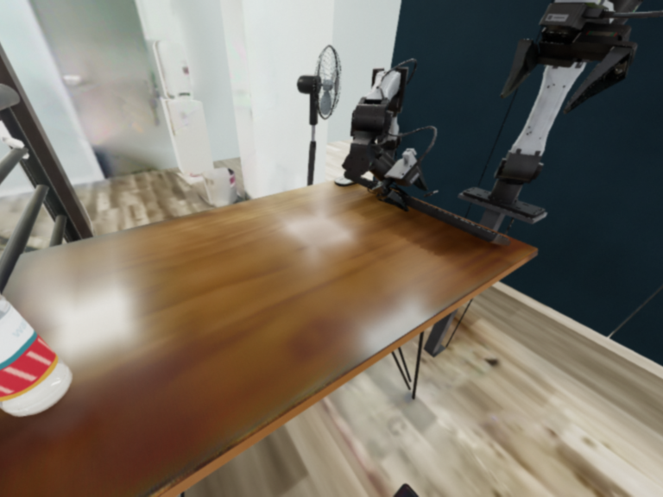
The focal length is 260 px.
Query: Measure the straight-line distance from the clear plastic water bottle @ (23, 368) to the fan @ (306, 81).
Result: 1942 mm
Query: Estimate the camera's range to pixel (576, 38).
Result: 444 mm
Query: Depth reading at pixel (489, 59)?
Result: 1428 mm
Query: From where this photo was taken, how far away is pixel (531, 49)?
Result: 488 mm
